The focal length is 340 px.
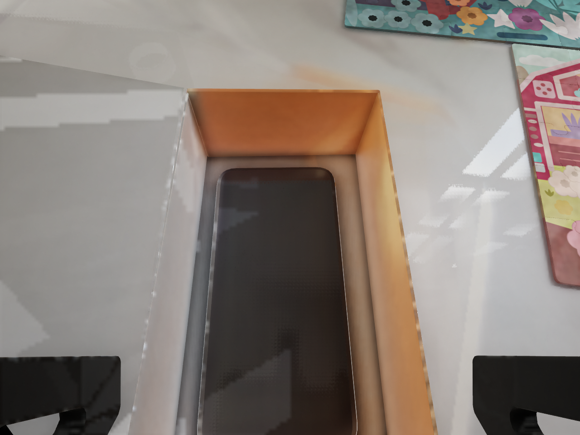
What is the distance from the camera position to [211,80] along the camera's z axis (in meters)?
0.298

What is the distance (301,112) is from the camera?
0.220 meters

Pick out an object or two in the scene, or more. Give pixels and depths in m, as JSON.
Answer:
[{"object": "black phone", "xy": [293, 314], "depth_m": 0.199}]

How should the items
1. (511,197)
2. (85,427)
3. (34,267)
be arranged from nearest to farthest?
1. (85,427)
2. (34,267)
3. (511,197)

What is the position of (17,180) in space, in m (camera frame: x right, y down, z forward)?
(-0.126, -0.017, 0.156)

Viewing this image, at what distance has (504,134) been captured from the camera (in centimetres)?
27.5

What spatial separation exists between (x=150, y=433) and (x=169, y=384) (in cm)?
2.6

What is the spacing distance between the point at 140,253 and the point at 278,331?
0.089m

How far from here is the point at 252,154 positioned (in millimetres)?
258

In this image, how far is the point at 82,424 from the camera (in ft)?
0.233

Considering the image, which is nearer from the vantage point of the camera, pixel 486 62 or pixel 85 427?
pixel 85 427

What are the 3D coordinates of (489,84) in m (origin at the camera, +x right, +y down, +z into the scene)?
(0.177, -0.119, 0.299)

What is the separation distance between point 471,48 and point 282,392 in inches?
13.33

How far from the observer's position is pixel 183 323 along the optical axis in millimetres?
197

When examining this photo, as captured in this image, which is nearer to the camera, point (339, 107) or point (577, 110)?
point (339, 107)

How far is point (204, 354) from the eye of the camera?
190 millimetres

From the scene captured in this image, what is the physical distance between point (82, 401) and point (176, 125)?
153 millimetres

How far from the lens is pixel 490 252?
232mm
